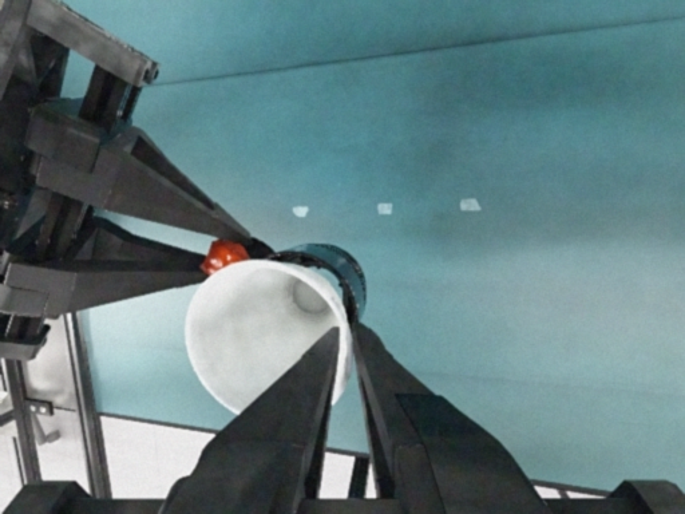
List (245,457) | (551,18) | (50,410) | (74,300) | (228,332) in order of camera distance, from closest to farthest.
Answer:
(245,457)
(74,300)
(228,332)
(551,18)
(50,410)

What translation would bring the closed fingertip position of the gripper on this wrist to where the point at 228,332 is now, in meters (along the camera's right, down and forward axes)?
(-0.065, 0.006, 0.019)

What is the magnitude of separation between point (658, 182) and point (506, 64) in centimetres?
17.9

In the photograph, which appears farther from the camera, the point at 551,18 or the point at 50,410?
the point at 50,410

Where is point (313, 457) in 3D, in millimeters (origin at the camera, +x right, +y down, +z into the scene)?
(-10, 68, 100)

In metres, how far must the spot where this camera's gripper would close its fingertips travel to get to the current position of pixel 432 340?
0.226

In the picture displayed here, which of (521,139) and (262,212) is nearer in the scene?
(521,139)

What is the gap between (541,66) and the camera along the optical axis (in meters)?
0.276

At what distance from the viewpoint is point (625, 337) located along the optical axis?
0.969 feet

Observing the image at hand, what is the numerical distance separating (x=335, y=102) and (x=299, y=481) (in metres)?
0.335

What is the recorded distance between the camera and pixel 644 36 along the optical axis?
0.257 metres

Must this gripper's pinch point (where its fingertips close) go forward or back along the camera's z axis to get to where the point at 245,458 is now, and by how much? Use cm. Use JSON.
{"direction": "back", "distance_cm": 7.8}

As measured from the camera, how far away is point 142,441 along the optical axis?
143.8cm

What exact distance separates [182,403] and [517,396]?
1.445 feet

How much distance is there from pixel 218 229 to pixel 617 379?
0.406m

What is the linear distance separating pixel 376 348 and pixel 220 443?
2.52 inches

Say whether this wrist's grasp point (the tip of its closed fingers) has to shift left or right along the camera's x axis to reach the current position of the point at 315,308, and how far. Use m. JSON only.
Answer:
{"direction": "left", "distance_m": 0.021}

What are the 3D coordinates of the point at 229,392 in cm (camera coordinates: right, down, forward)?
(-5.7, 6.8, 14.7)

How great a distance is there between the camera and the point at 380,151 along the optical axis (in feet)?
1.037

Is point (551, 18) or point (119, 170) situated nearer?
point (119, 170)

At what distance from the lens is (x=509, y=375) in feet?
1.062

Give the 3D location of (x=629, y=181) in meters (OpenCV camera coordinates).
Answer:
(0.271, -0.071, 0.276)

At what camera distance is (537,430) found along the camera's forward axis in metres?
0.327

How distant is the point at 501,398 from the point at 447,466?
0.329 meters

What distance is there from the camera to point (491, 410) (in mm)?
334

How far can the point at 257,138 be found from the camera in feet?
1.120

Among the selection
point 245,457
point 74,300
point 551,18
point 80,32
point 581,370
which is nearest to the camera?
point 245,457
